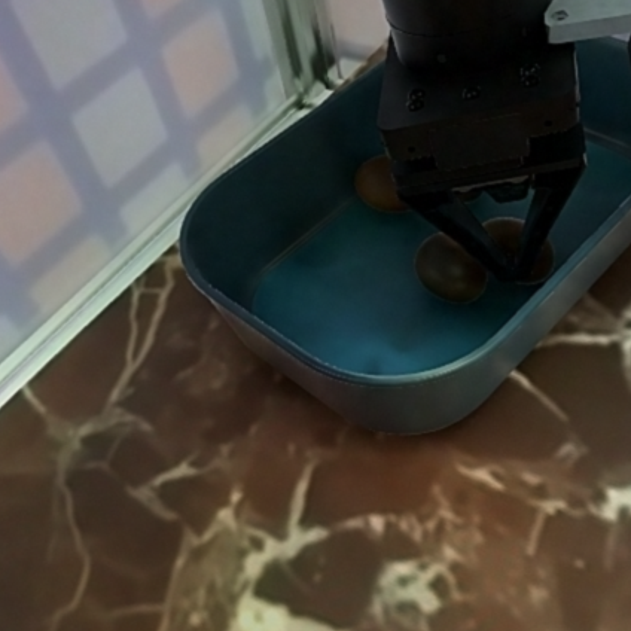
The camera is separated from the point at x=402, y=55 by 26 cm.
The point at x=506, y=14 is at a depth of 23 cm.
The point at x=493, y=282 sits 35 cm from the camera.
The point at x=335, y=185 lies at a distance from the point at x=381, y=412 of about 16 cm.
